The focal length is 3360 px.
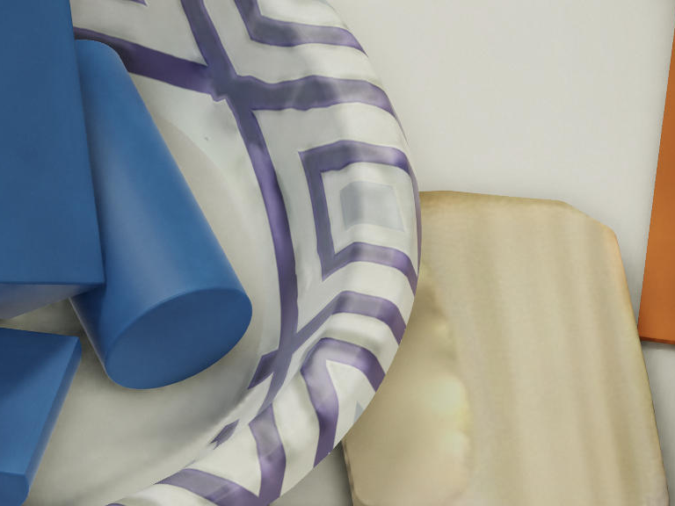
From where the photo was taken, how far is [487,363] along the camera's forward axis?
1.964 feet

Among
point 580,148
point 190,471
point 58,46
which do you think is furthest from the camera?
point 580,148

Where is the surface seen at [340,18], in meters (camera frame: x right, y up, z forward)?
(0.001, 0.042, 0.604)

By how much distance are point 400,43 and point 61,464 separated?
0.113m

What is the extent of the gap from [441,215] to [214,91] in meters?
0.048

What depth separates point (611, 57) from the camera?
2.119 feet

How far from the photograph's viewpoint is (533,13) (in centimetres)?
65.2

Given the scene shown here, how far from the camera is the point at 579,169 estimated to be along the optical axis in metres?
0.631

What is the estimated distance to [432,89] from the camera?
0.642 metres

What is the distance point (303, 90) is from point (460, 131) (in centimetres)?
4.6

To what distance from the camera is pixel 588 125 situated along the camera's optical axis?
637 mm

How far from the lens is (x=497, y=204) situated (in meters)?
0.618

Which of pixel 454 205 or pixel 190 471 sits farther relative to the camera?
pixel 454 205

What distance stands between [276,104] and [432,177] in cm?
3.8

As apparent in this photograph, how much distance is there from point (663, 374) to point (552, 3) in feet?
0.284

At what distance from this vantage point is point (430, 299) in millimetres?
606

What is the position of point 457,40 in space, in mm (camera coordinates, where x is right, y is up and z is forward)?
(23, 41, 648)

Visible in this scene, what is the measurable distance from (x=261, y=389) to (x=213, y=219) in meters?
0.044

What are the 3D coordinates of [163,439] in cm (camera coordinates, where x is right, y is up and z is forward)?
(-3.1, -3.3, 59.5)

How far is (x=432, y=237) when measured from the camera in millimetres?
614

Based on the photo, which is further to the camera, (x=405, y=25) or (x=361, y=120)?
(x=405, y=25)

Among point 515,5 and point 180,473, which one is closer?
point 180,473

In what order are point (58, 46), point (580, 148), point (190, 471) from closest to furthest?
point (190, 471)
point (58, 46)
point (580, 148)
